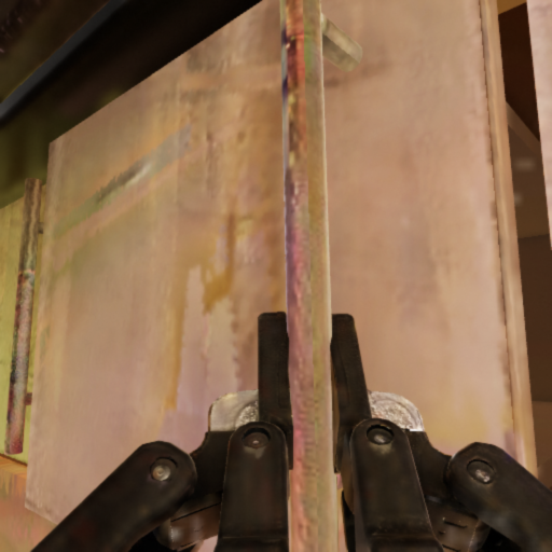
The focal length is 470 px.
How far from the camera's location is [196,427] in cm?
19.6

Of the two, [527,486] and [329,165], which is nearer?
[527,486]

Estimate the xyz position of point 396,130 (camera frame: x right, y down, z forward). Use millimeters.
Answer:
(38, -45, 148)

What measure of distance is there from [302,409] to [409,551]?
46 mm

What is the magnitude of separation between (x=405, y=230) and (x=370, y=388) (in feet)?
0.161

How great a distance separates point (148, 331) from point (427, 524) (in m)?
0.170

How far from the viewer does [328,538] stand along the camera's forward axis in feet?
0.374

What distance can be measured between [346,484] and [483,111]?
0.104 metres

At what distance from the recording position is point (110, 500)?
8.5cm

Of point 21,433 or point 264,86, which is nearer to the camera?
point 264,86

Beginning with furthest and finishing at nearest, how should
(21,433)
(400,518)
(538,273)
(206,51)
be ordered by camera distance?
1. (538,273)
2. (21,433)
3. (206,51)
4. (400,518)

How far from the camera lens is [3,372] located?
0.445 m

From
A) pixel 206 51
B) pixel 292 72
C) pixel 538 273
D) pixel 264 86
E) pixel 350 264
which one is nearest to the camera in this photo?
pixel 292 72

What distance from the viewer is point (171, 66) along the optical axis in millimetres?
238

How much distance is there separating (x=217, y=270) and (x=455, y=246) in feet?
0.328

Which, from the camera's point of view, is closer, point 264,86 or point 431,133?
point 431,133

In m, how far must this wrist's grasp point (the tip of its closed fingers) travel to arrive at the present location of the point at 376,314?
0.024

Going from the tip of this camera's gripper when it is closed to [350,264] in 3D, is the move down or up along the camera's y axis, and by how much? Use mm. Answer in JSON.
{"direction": "up", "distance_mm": 21}

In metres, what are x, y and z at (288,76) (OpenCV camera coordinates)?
(0.003, -0.056, 0.132)

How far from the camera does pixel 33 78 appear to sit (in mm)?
295

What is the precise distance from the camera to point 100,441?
245mm

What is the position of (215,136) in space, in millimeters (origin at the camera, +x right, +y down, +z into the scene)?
(-27, -61, 209)

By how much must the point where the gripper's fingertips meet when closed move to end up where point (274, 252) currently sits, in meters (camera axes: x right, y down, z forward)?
(-0.010, -0.026, 0.038)

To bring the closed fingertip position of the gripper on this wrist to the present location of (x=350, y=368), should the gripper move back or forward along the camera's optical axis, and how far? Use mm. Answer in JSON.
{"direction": "back", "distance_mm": 24}

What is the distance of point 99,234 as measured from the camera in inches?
10.62

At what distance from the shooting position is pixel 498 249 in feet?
0.407

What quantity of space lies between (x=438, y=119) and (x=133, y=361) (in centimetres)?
17.4
